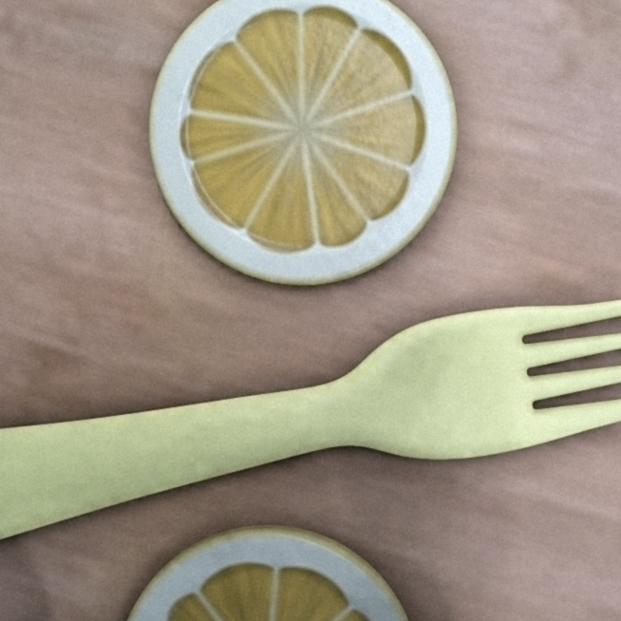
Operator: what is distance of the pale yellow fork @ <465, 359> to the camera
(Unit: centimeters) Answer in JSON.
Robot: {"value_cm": 13.8}
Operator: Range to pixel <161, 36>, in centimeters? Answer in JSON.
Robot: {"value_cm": 14.3}
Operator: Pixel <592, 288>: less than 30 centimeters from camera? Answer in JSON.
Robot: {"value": true}
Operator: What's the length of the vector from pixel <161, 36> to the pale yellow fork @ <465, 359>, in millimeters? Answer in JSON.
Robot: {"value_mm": 85}
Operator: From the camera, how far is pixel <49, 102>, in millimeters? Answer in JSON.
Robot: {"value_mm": 145}
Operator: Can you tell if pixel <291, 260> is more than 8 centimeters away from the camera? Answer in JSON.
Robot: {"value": true}
